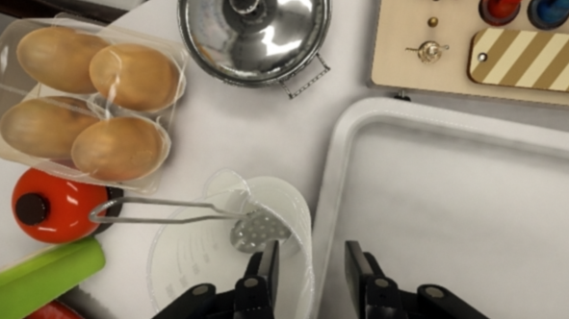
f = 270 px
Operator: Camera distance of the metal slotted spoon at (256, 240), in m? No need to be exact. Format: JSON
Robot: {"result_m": 0.21}
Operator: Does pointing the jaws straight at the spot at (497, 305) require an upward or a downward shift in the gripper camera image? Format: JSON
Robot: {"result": "down"}
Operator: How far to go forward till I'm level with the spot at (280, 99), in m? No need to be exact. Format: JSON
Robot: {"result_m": 0.06}
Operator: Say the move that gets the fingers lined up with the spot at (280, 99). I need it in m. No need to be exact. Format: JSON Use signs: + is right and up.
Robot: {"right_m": -0.02, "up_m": 0.09}
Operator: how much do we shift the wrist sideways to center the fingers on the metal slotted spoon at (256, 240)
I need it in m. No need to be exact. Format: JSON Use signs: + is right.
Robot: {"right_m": -0.04}
